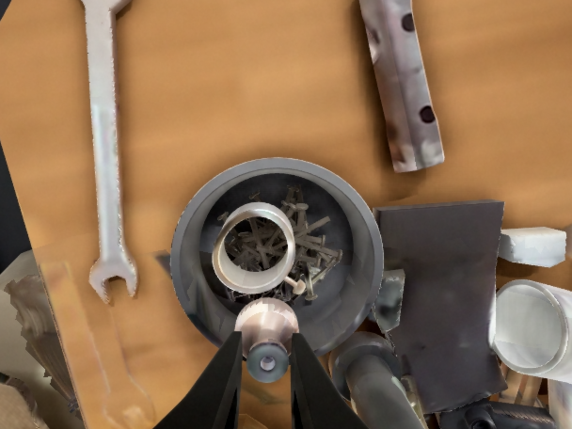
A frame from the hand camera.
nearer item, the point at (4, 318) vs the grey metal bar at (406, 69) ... the grey metal bar at (406, 69)
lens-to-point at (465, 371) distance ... 143 mm
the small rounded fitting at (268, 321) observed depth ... 105 mm
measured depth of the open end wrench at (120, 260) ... 135 mm
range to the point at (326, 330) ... 127 mm
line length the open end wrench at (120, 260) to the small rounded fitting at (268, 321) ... 72 mm
